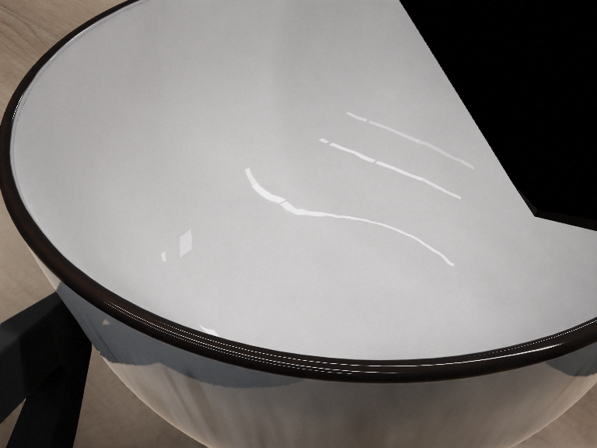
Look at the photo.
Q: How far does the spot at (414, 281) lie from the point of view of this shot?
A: 15.9 centimeters
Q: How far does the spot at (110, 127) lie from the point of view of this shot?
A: 14.9 centimeters
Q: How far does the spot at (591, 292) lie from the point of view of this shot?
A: 13.3 centimeters
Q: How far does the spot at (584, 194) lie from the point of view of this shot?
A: 1.8 centimeters
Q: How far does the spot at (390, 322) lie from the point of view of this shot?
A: 15.1 centimeters
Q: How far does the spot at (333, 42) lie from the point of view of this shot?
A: 17.2 centimeters
